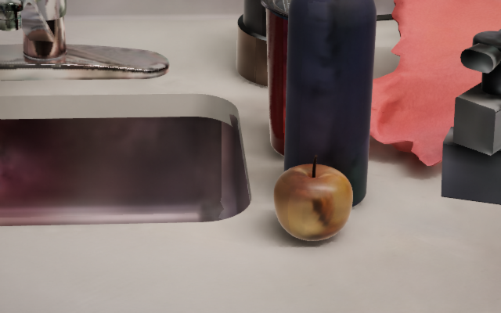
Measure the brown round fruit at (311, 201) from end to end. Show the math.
True size ≈ 6.6 cm
Opposite edges: (277, 219), (349, 182)
Size in pixels = √((349 - 277)² + (219 - 182)²) = 81 px
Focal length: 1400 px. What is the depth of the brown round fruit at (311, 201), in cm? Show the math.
Depth = focal length × true size / size in pixels = 1400 × 6.6 / 81 = 114.1 cm
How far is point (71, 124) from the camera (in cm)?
142.3
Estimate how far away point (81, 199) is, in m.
1.46
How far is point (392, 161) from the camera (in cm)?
128.4
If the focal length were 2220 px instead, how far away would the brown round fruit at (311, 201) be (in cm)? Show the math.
Depth = focal length × true size / size in pixels = 2220 × 6.6 / 81 = 180.9 cm
